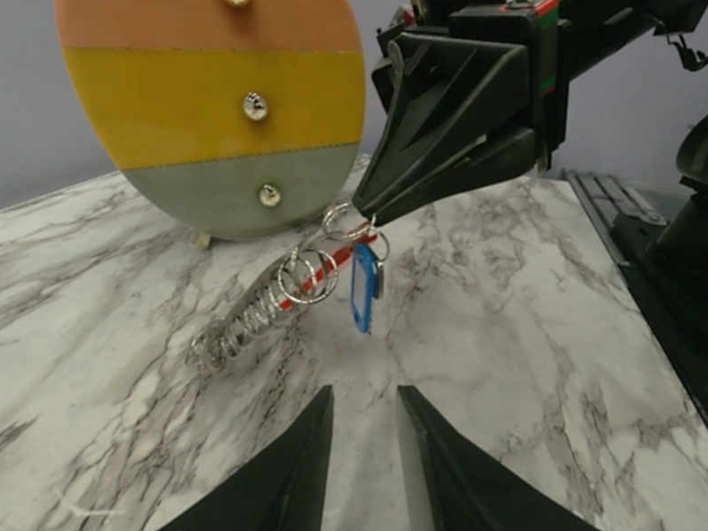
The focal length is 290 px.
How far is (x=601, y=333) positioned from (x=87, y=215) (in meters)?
0.562

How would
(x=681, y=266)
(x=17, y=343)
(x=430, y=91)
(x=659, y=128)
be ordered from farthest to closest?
(x=659, y=128) > (x=681, y=266) > (x=17, y=343) > (x=430, y=91)

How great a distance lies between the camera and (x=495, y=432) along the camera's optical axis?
17.1cm

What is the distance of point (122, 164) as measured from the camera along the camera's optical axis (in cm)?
23.3

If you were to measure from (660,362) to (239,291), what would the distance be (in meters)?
0.334

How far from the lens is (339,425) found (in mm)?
175

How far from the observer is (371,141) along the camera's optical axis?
2.026ft

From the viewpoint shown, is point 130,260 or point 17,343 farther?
point 130,260

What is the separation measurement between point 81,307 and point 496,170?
1.057 ft

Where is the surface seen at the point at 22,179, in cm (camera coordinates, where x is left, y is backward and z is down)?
(46.4, -41.8, -12.4)

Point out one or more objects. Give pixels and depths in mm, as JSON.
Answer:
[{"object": "round cabinet", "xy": [262, 34], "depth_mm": 221}]

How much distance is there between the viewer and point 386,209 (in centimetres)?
11.8

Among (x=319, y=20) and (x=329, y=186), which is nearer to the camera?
(x=319, y=20)

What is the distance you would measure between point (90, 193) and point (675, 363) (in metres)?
0.664

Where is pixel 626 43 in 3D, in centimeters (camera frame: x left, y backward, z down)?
(-13.8, -13.7, -11.3)

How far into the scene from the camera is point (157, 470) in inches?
6.25

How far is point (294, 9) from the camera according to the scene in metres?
0.221

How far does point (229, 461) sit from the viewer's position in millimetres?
162
